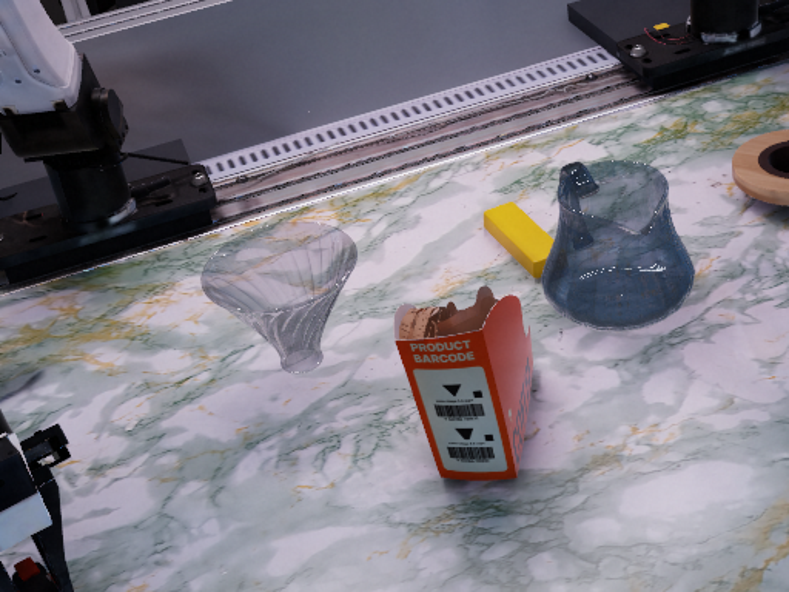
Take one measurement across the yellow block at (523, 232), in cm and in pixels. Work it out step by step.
True span ≈ 3.2 cm
Opposite edges: (506, 249), (534, 222)
Span in pixels = √((534 - 506)² + (249 - 222)²) = 39 px
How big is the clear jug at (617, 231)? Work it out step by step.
True span ≈ 12.5 cm
Opposite edges: (617, 160), (617, 331)
Span in pixels = 331 - 160 = 171 px
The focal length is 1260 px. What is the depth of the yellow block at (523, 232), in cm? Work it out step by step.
Distance from the camera = focal length × true span / span in pixels = 1260 × 3.2 / 39 = 103.4 cm
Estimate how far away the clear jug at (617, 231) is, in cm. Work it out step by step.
Distance from the camera = focal length × true span / span in pixels = 1260 × 12.5 / 171 = 92.1 cm
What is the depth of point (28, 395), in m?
0.94
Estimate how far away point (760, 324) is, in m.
0.88
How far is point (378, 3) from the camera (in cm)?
145.5
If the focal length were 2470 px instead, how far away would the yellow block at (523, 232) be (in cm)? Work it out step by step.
Distance from the camera = focal length × true span / span in pixels = 2470 × 3.2 / 39 = 202.7 cm
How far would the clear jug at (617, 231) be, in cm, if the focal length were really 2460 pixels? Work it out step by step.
Distance from the camera = focal length × true span / span in pixels = 2460 × 12.5 / 171 = 179.8 cm
